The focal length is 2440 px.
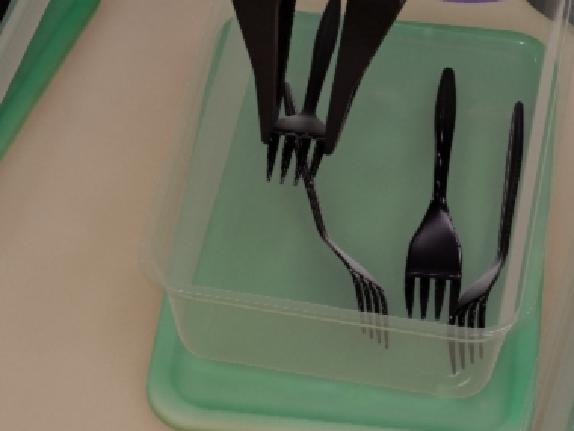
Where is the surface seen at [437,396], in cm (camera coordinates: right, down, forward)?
(6.0, 7.2, 96.9)

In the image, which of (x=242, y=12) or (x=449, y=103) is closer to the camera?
(x=242, y=12)

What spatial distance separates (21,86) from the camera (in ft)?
3.527

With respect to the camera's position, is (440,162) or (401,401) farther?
(440,162)

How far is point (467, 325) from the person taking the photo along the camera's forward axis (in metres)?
0.972

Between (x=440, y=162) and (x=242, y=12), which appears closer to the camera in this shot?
(x=242, y=12)

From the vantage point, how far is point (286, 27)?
3.252 ft

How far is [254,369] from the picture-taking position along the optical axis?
3.207 feet

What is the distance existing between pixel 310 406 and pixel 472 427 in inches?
2.53

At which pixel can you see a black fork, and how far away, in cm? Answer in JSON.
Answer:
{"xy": [330, 26], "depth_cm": 106.4}

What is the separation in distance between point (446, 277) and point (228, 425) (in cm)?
11.4

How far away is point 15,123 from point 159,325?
5.10 inches

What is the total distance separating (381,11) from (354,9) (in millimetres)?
11

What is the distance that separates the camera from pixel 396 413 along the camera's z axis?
0.964 metres

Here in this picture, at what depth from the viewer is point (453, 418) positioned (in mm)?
963

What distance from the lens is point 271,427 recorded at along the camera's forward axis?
0.955 m

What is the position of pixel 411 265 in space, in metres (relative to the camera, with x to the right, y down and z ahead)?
(0.051, 0.021, 1.005)

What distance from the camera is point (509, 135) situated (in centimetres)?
105.1
